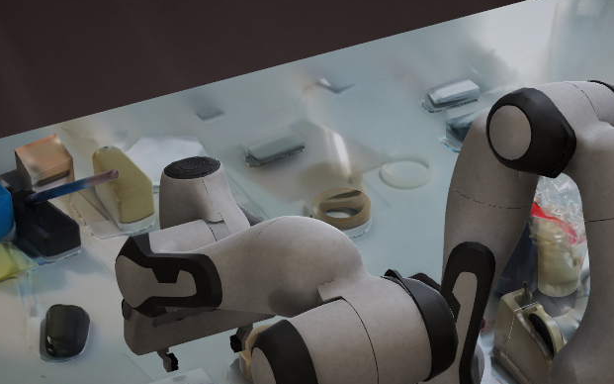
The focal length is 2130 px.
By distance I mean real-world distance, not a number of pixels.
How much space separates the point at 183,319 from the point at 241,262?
0.386 m

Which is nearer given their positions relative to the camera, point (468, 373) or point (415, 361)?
point (415, 361)

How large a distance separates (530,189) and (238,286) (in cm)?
56.2

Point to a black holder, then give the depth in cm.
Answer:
(30, 220), 342.0 cm

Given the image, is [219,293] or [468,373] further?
[468,373]

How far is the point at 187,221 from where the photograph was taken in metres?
2.561

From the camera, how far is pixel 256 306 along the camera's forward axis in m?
2.307

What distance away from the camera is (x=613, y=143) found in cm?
256.8

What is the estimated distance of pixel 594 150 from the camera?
8.460 feet

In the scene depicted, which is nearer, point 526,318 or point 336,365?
point 336,365

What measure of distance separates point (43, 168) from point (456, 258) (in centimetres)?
104.6

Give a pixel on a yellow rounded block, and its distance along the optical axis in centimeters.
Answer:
(134,215), 344.9 centimeters

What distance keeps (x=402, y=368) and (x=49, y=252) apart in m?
1.348

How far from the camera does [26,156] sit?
3.568 meters

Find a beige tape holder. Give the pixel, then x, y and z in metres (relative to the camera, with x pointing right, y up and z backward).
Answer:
(517, 348), at (0.308, -0.230, -3.117)

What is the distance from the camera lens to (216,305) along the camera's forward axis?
7.671 ft

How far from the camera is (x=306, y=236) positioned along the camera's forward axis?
220.6 centimetres

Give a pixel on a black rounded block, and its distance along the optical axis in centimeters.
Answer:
[75,326], 324.1 centimeters

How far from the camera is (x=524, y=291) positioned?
3143 mm

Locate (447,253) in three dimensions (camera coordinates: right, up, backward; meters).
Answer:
(0.180, -0.079, -2.728)

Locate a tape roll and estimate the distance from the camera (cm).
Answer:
(351, 198), 348.7 cm

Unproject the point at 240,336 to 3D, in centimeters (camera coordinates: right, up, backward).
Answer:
(-8.5, -18.5, -273.3)
